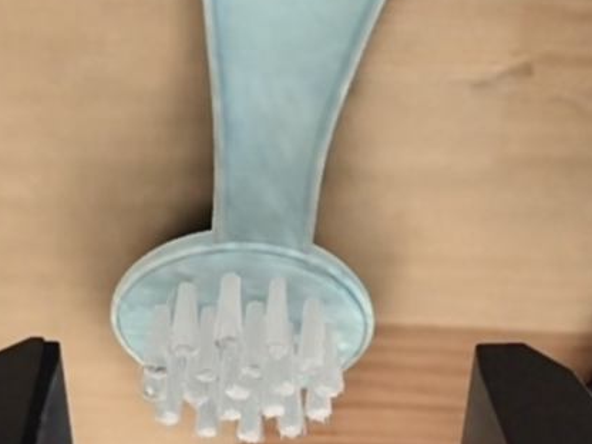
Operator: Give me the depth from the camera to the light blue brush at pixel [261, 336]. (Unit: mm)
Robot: It's 150 millimeters away.
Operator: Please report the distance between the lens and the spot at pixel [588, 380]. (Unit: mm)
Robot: Depth: 182 millimeters.
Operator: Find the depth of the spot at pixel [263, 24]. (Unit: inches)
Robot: 5.8 inches, roughly.
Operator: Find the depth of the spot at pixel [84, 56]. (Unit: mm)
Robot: Roughly 151 millimeters.
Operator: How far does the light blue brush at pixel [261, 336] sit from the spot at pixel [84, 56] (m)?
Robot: 0.049 meters or so.
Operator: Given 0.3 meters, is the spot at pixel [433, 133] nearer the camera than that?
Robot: yes
